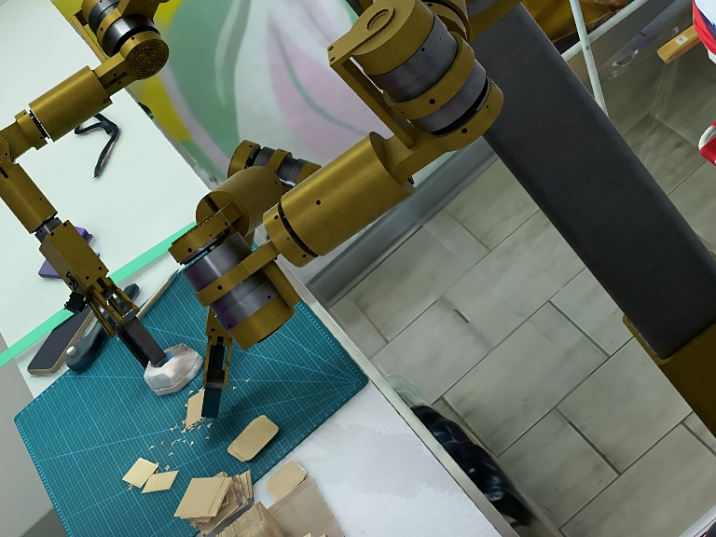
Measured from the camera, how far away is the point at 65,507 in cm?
314.5

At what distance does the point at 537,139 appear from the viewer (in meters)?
2.918

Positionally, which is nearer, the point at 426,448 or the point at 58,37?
the point at 426,448

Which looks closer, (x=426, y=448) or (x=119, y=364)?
(x=426, y=448)

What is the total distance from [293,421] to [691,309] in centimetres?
57.4

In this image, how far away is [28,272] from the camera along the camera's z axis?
3.761 metres

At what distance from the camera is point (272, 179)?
2706 mm

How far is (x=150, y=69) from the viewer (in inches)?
130.12

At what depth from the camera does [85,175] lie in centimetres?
389.4

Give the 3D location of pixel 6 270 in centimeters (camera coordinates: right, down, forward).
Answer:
(-59.0, 0.4, 381.7)

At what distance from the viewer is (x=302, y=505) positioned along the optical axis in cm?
279.9

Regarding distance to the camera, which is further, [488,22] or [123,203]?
[123,203]

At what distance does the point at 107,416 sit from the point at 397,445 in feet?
2.065

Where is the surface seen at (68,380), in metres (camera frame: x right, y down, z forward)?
(-0.433, 0.168, 3.400)

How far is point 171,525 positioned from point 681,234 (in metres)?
0.777

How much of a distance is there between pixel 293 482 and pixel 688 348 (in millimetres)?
613

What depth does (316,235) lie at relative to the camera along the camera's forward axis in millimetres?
2479
